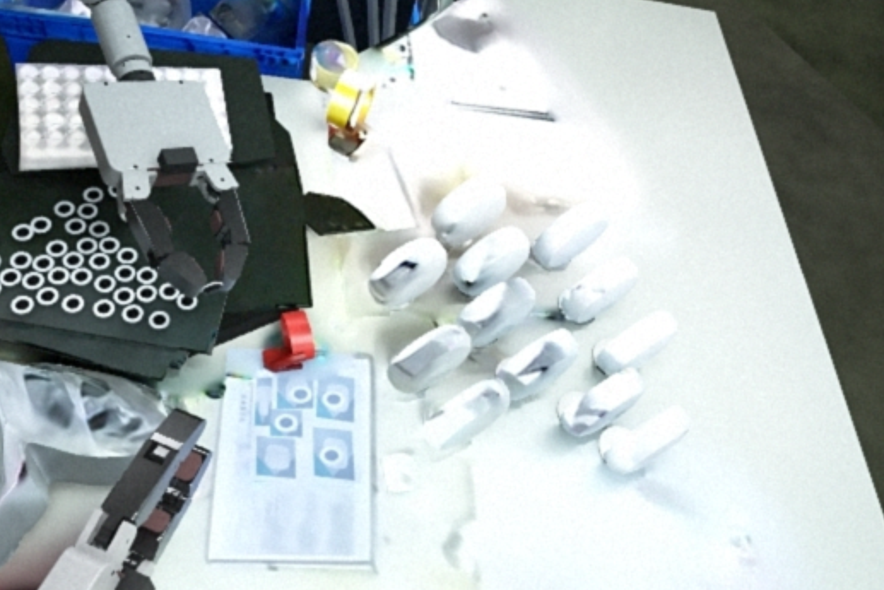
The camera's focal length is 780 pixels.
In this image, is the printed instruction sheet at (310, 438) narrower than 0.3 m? Yes.
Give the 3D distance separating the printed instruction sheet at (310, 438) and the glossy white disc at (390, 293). 0.238 m.
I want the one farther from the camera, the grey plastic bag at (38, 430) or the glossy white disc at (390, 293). The glossy white disc.
